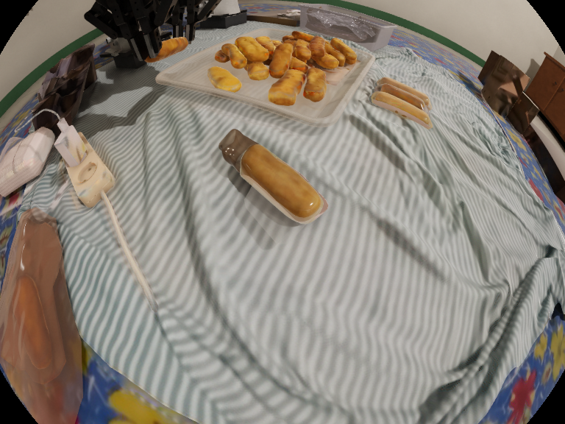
the fried stick near x=295, y=79 / the clear plastic storage box near x=360, y=29 distance ... 0.49 meters
the brown translucent sheet near x=34, y=258 depth (from camera) ... 0.14 meters
the fried stick near x=295, y=79 depth (from camera) ... 0.35 meters
viewer distance to the clear plastic storage box near x=360, y=29 ... 0.54 meters
estimated depth of point x=425, y=366 ... 0.15 meters
the brown translucent sheet near x=34, y=258–point x=378, y=403 distance ... 0.39 meters
point x=37, y=169 depth ... 0.23 meters
point x=265, y=322 range from camera ... 0.17 meters
